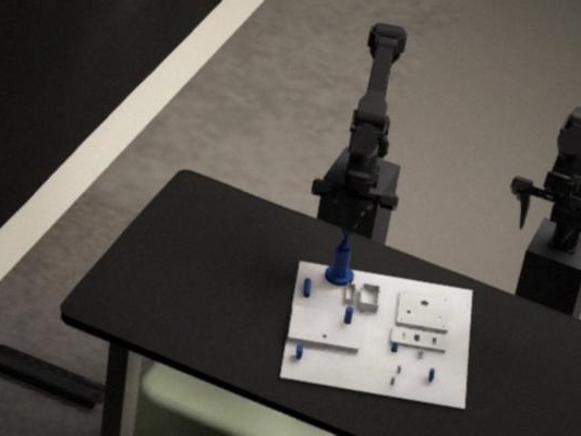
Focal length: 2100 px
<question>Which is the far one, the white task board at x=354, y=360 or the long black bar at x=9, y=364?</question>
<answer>the long black bar</answer>
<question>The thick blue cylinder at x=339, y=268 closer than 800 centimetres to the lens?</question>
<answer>yes</answer>
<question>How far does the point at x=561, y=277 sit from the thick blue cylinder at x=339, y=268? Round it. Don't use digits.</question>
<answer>fifty-five centimetres</answer>
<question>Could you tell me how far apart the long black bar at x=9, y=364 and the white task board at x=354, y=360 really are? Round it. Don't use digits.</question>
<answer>one hundred thirty-nine centimetres</answer>
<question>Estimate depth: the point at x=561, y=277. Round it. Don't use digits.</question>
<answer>four hundred seventy-five centimetres</answer>
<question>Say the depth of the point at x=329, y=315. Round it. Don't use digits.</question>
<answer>four hundred forty-five centimetres</answer>
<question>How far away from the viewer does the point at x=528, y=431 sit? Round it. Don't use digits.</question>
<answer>four hundred twenty-eight centimetres</answer>
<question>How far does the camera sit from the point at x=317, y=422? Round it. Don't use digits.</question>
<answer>four hundred twenty-three centimetres</answer>
